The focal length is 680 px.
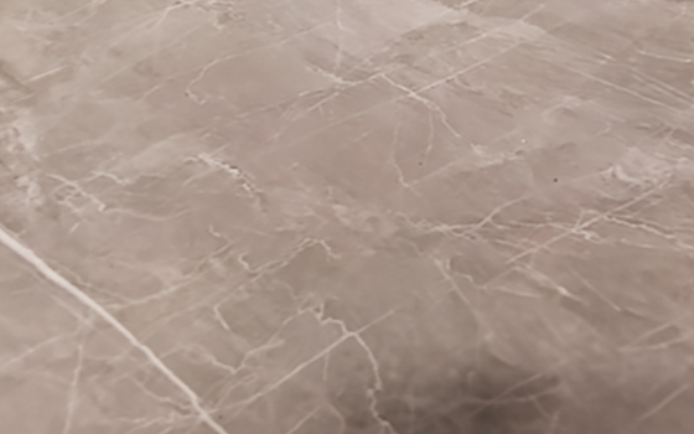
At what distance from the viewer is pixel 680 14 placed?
0.932ft

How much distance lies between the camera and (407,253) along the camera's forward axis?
0.736 ft

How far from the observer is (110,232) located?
0.23 metres

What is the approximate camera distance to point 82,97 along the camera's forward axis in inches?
10.79

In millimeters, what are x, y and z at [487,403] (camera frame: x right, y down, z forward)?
(40, 53, 195)

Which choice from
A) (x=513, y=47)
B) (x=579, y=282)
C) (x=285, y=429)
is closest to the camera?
(x=285, y=429)

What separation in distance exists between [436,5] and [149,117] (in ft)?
0.43

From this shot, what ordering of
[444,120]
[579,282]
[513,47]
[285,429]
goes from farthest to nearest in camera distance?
1. [513,47]
2. [444,120]
3. [579,282]
4. [285,429]

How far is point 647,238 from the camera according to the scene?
0.731ft

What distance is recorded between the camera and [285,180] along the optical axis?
0.24 meters

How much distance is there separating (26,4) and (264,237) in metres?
0.18

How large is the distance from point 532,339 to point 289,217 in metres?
0.09

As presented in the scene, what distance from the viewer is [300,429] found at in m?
0.19

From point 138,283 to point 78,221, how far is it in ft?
0.12

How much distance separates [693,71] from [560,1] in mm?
63

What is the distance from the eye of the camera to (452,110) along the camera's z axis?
259 millimetres

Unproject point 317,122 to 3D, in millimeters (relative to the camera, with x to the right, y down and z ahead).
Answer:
(-11, -36, 260)

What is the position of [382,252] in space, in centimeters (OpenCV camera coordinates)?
(1.2, 1.2, 22.5)

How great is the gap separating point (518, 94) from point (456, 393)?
0.404 feet

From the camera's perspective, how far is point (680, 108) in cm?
25.4

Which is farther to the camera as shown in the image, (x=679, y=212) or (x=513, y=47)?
(x=513, y=47)

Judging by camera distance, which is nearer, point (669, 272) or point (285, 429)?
point (285, 429)

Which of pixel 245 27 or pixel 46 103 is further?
pixel 245 27
